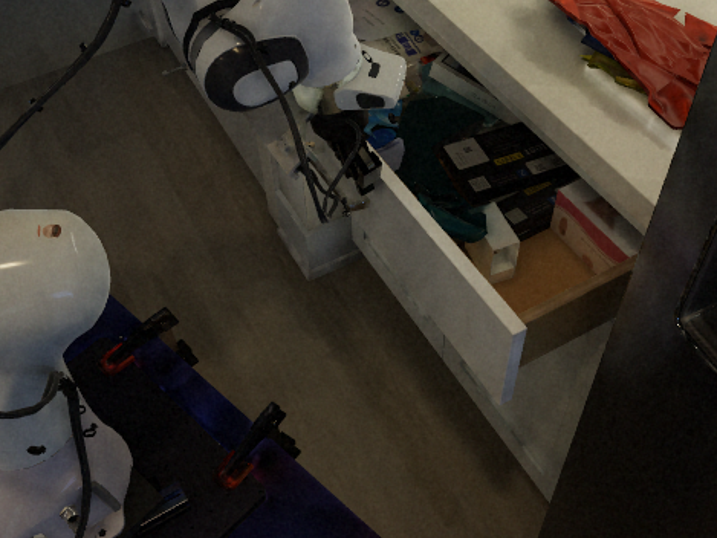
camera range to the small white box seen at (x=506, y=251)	1.091 m
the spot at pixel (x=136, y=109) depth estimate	2.477 m
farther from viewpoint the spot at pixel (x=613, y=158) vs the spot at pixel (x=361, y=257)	The spot at pixel (x=361, y=257)
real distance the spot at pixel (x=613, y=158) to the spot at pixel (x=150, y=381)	0.602 m
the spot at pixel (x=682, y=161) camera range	0.718 m
